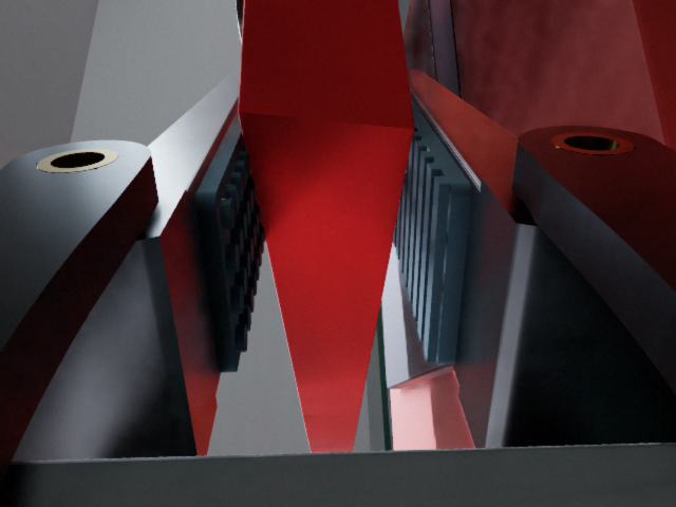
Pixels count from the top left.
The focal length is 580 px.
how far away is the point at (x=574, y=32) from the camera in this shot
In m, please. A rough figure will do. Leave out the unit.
0.13
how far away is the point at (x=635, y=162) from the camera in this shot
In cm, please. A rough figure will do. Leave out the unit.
4
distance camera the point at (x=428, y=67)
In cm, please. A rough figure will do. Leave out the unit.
24
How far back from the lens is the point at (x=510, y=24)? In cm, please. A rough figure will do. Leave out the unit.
17
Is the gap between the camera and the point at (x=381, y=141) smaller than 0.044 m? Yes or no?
No
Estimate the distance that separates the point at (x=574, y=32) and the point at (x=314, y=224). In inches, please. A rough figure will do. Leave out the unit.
3
